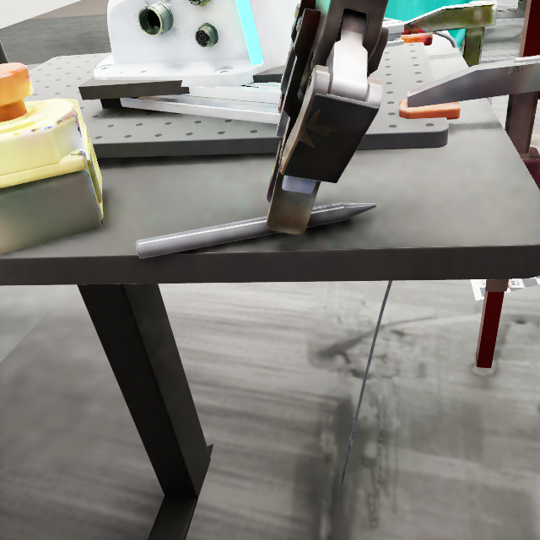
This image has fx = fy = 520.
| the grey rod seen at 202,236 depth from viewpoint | 0.29m |
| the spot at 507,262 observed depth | 0.27m |
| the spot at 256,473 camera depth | 1.00m |
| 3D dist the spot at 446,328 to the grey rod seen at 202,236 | 1.08m |
